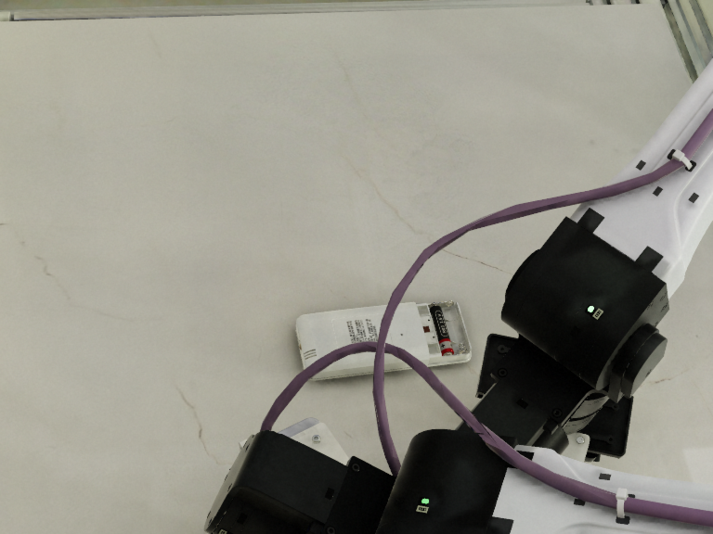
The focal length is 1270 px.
How far away from the viewer does the battery at [439, 324] sit, in centimeters? -> 97.9 centimeters
Looking at this photo, would you say point [270, 88] is nearer to the camera than point [678, 425]? (Y/N) -> N
Tell me the distance from the viewpoint to point [536, 99]. (in centimeters) -> 116.1 centimeters
I need to know: is point [309, 256] over 200 centimeters from the camera? (Y/N) -> N
Depth reading at point [373, 117], in centimeters? -> 113.1 centimeters
From the viewpoint of this shot, is point [326, 146] under 170 centimeters away? (Y/N) -> Y
